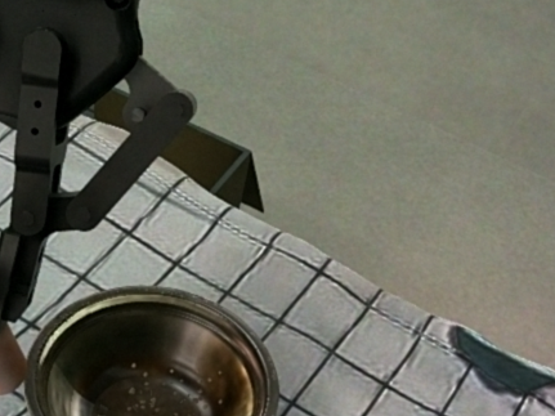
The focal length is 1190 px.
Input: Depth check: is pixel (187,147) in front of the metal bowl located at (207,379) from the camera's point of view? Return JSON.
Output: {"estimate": false}
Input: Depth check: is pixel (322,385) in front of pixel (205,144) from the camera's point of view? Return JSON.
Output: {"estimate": true}
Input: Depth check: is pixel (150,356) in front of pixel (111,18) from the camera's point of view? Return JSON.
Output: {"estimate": false}
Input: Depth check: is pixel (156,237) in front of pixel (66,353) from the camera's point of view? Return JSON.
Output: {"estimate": false}
